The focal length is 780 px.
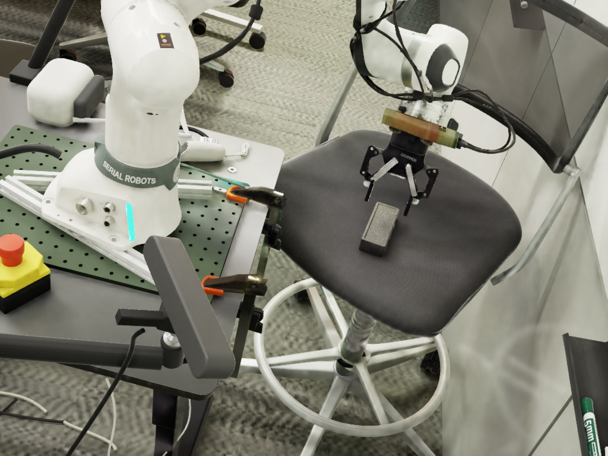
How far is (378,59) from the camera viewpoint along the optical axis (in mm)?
1365

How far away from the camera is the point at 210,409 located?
2063mm

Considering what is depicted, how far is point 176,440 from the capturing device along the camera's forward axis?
1709 millimetres

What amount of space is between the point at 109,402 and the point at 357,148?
0.930 m

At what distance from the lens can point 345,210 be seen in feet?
5.193

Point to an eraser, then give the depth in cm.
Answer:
(383, 228), 151.9 cm

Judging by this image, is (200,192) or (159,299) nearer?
(159,299)

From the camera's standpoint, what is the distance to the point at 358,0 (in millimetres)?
1278

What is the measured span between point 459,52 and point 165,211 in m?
0.601

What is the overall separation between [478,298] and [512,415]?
0.504 meters

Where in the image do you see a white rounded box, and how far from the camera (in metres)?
(66,97), 1.422 metres

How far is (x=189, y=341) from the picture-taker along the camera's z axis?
721mm

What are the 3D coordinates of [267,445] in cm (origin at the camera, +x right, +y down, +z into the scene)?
(-9.4, 56.2, 201.6)

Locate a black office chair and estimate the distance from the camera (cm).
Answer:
[449, 276], 147.9 cm

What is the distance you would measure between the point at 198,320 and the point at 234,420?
1391 millimetres

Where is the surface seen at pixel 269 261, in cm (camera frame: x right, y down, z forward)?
(-11.0, 10.8, 250.2)

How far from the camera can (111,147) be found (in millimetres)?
1166

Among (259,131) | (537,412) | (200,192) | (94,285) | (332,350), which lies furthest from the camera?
(259,131)

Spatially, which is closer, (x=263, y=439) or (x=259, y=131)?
(x=263, y=439)

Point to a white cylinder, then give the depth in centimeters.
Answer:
[205,155], 145.6 centimeters

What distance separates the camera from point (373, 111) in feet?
10.666
